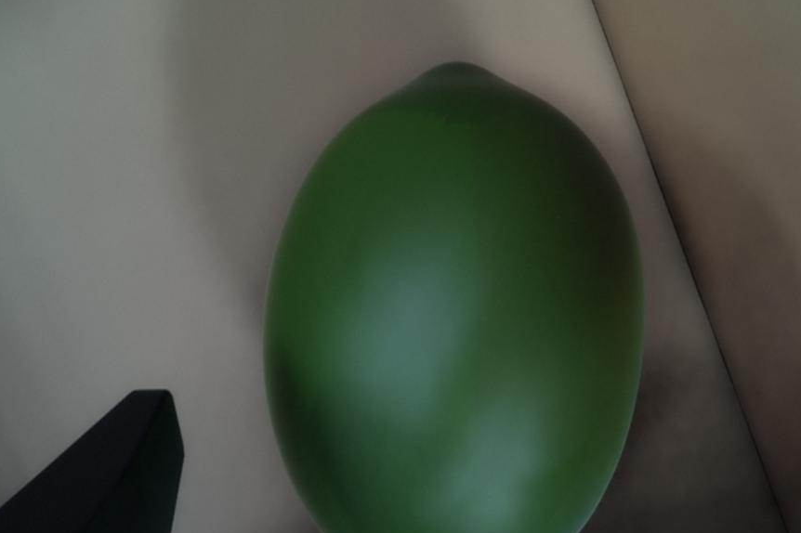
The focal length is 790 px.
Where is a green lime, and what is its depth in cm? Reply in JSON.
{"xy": [453, 233], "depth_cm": 9.7}
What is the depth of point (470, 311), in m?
0.095
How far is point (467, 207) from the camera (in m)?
0.098
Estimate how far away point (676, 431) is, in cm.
16.4
